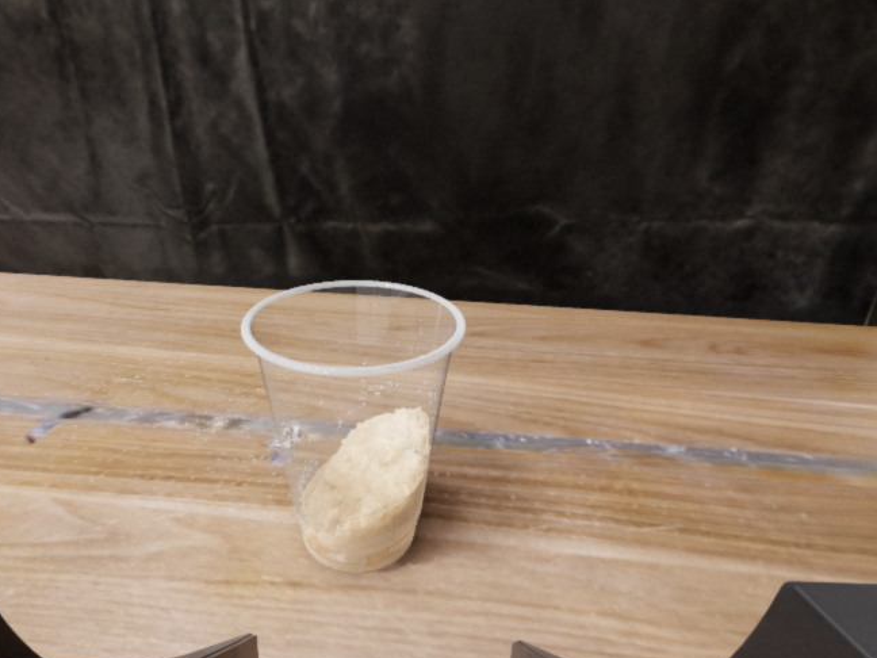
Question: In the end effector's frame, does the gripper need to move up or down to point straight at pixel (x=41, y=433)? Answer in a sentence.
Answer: In gripper coordinates, pointing straight at pixel (x=41, y=433) requires the gripper to move down.

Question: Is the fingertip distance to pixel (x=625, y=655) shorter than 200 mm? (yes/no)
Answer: yes

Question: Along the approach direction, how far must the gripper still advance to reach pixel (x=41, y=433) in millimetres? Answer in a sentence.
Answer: Along the tool axis, pixel (x=41, y=433) sits beyond the tool tip by 184 mm.

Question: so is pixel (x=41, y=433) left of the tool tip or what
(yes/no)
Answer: yes

